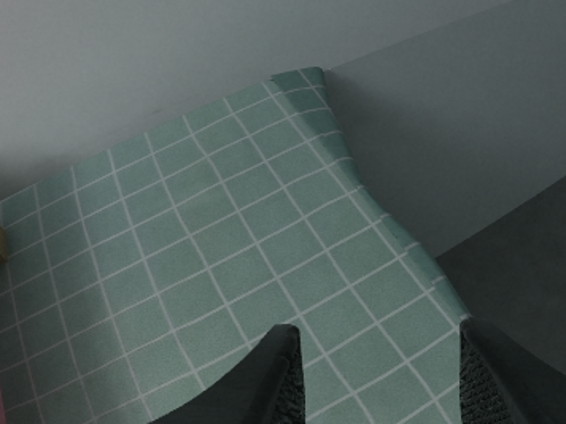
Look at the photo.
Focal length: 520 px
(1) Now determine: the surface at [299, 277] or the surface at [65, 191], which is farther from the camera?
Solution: surface at [65, 191]
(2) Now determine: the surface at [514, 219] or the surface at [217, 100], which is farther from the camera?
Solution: surface at [514, 219]
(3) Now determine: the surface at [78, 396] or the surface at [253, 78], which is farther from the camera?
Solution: surface at [253, 78]
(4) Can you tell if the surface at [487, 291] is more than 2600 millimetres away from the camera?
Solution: no
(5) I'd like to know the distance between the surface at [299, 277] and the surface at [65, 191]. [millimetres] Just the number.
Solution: 276
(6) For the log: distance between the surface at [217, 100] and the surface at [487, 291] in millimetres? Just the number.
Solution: 887
